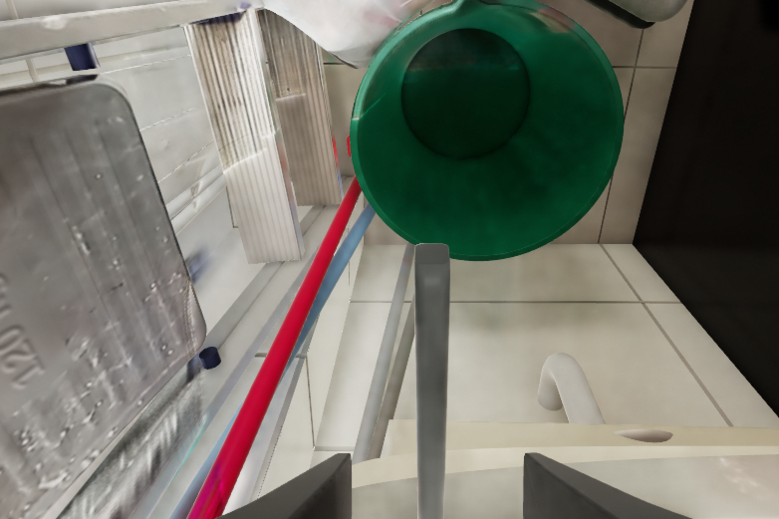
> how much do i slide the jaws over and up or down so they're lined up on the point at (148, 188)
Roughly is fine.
left by 23cm / up by 6cm
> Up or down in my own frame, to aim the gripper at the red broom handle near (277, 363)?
down
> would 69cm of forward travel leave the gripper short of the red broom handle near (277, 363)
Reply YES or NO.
NO
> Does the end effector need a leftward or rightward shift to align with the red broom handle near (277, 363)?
left
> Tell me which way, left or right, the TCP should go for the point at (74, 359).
left
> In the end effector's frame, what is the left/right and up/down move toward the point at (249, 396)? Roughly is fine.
left by 15cm / down by 13cm
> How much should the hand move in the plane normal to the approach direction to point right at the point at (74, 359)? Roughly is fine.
left by 24cm / down by 6cm
